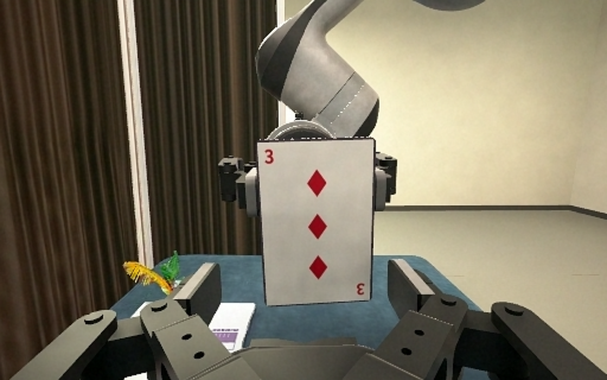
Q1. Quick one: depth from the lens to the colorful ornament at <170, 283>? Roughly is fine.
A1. Close to 50cm.

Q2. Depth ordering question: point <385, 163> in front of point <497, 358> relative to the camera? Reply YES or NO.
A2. NO

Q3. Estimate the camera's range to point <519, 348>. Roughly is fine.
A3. It's 8cm away.

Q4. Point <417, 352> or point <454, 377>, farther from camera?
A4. Point <454, 377> lies farther out.

